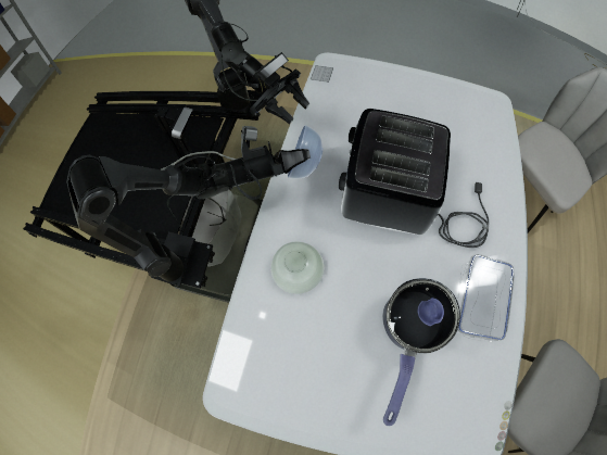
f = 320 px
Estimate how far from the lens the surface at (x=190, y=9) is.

Around 28.6 in.

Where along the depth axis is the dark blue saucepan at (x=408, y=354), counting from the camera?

Around 24.7 in.

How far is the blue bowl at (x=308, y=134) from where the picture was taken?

Around 27.3 in.

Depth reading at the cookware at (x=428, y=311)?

Around 24.3 in.

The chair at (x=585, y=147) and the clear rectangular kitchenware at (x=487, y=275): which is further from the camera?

The chair.

